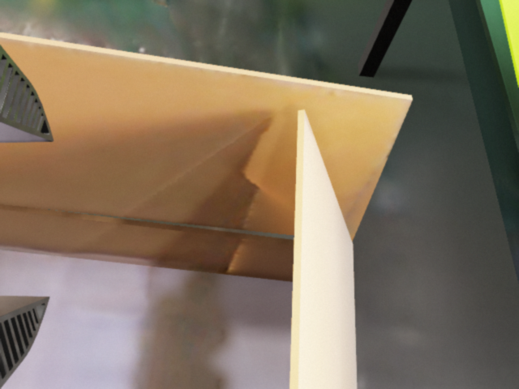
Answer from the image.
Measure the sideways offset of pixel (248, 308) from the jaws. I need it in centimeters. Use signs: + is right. 3.1
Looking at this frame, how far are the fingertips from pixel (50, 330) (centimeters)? 33.6
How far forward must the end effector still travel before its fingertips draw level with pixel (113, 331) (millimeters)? 303
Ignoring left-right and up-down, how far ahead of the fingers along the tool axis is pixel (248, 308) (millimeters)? 346
